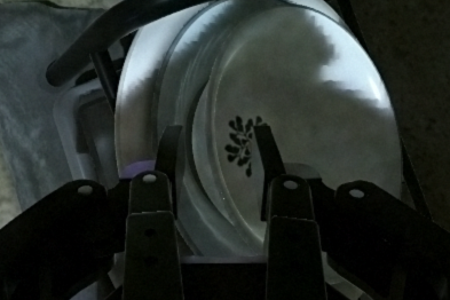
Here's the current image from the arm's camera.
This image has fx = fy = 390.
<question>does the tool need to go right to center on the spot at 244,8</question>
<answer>Yes.</answer>
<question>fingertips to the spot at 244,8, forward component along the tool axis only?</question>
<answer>9.6 cm in the pointing direction.</answer>
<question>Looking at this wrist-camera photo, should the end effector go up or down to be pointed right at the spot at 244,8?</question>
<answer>Up.</answer>
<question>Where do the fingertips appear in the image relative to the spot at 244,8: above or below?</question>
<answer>In the image, the fingertips are below the spot at 244,8.</answer>
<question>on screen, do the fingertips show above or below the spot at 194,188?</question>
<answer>The fingertips appear above the spot at 194,188 in the image.</answer>
